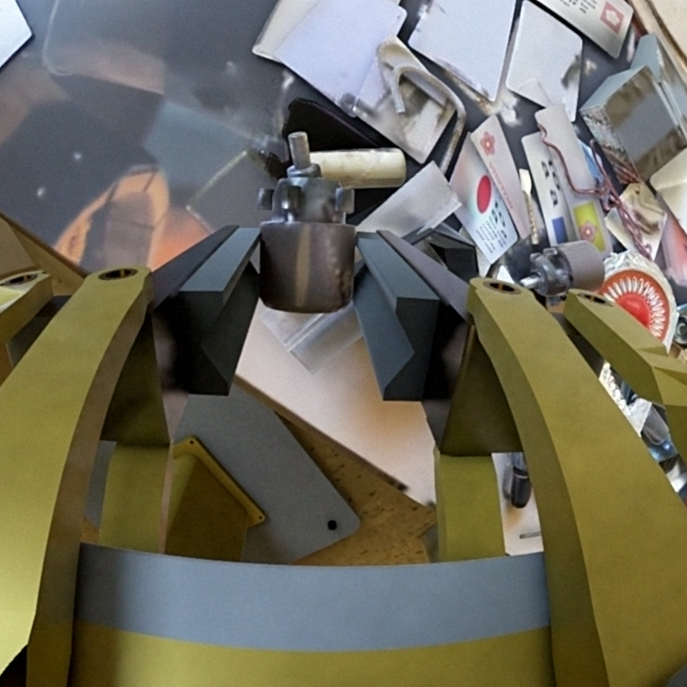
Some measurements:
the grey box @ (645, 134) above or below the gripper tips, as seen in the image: Above
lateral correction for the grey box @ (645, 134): Right
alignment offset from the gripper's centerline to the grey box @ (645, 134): Right: 179 mm and up: 75 mm
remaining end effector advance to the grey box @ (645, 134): 52 mm
